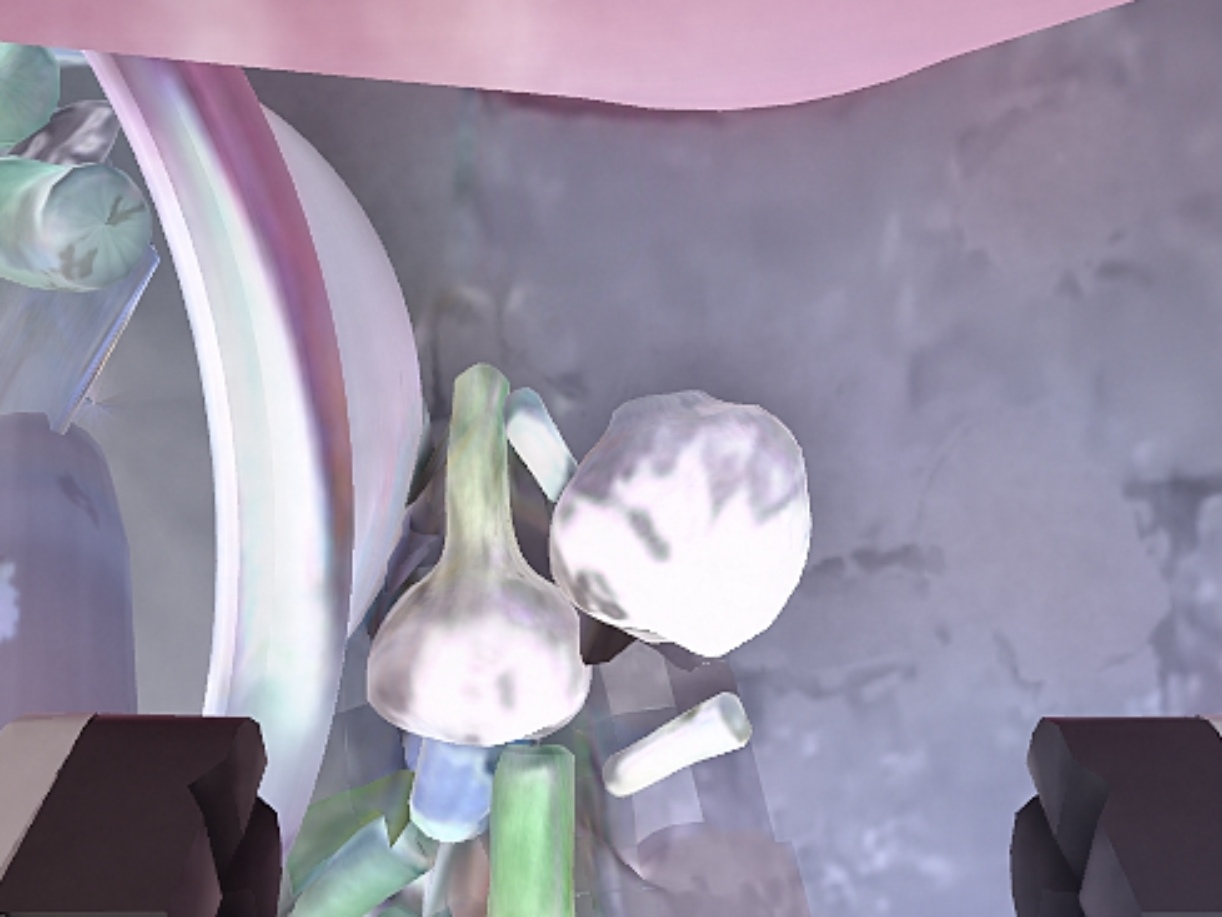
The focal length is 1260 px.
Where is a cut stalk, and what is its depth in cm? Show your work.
Pixel: (106, 223)
Opposite edges: (47, 289), (58, 164)
Size in pixels = sqrt((58 - 47)^2 + (289 - 164)^2) = 125 px
Actual size ≈ 1.9 cm
Distance = focal length * actual size / size in pixels = 1260 * 1.9 / 125 = 19.2 cm
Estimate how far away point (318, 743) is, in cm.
14.3
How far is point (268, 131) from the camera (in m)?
0.142
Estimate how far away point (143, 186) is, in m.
0.264
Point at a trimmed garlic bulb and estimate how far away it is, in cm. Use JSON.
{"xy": [705, 478], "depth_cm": 22.1}
